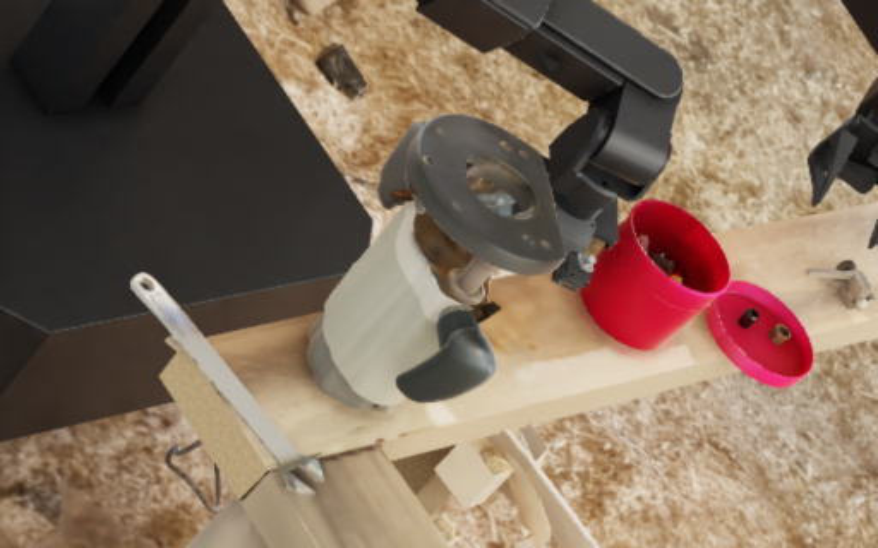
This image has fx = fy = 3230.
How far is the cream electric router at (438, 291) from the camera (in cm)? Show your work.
Physical size ≈ 24.8 cm
Opposite edges: (387, 405), (509, 133)
Size in the image = √((509 − 387)² + (405 − 133)²) = 298 px
Depth = focal length × physical size / size in the image = 3230 × 24.8 / 298 = 268.8 cm
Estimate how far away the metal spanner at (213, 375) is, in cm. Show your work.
Physical size ≈ 20.7 cm
Opposite edges: (130, 282), (295, 467)
Size in the image = √((295 − 130)² + (467 − 282)²) = 248 px
Depth = focal length × physical size / size in the image = 3230 × 20.7 / 248 = 269.6 cm
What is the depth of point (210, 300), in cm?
342.9
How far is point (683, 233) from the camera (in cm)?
304.9
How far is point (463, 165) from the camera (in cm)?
261.0
